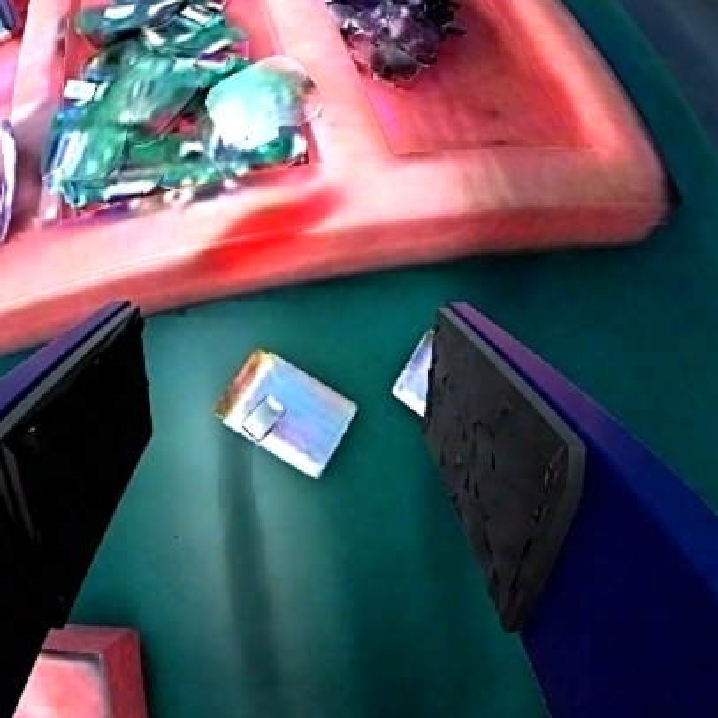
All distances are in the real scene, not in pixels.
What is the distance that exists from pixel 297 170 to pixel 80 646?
15.7 cm

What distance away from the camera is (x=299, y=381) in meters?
0.167

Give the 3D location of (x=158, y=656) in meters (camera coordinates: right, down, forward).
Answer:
(-0.064, 0.096, 0.139)

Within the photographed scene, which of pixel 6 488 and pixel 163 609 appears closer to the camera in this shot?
pixel 6 488

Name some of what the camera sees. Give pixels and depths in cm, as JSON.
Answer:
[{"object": "small rectangular block", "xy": [322, 421], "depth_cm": 16.4}]

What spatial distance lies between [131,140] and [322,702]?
0.202m

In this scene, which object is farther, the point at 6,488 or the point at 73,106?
the point at 73,106

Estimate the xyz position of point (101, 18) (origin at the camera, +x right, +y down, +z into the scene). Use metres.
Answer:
(-0.106, -0.158, 0.179)

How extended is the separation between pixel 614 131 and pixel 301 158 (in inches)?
5.02

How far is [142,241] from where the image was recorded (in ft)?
0.474

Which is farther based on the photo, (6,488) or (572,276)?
(572,276)

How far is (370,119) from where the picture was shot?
0.167 metres

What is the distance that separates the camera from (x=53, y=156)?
149 mm

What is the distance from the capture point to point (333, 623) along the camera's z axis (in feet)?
0.493

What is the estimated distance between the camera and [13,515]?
0.040m

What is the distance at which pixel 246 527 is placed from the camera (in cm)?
15.6

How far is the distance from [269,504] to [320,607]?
3.7 cm

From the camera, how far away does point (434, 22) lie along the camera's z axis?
0.191 meters
